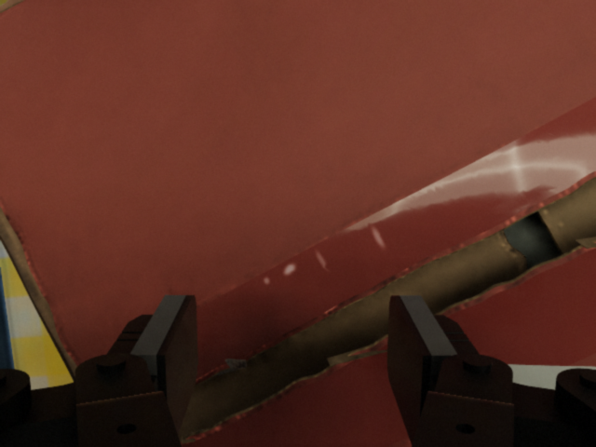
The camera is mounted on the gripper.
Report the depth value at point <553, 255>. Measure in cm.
22.3 centimetres.
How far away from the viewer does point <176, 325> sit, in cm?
13.5 centimetres.
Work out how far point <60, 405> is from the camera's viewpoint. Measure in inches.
4.4 inches.
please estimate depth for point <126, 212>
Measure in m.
0.221 metres.
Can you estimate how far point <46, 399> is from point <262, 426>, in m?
0.099 metres.
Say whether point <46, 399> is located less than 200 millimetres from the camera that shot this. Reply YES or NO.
YES.
